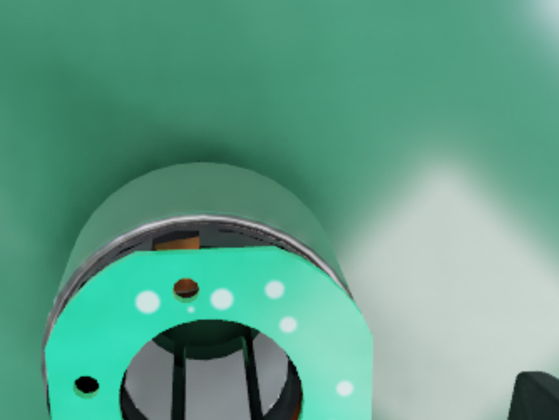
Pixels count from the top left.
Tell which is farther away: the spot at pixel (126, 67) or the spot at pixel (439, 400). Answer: The spot at pixel (439, 400).
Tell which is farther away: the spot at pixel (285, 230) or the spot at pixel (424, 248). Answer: The spot at pixel (424, 248).
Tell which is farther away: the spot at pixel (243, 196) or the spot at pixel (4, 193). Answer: The spot at pixel (4, 193).
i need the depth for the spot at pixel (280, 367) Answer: 5.3 inches.
